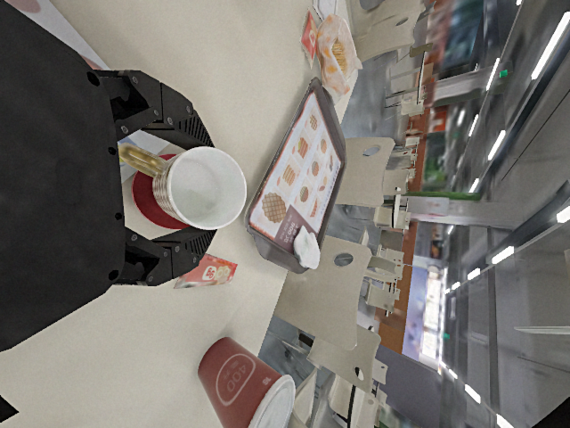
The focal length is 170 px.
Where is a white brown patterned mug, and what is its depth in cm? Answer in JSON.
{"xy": [213, 183], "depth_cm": 21.9}
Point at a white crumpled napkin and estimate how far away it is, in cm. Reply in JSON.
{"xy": [308, 253], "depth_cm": 39.9}
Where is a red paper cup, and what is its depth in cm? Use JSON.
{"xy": [231, 400], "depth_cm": 19.7}
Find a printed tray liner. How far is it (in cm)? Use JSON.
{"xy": [310, 152], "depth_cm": 42.1}
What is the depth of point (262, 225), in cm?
31.7
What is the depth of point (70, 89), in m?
0.05
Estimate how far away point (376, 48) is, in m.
1.02
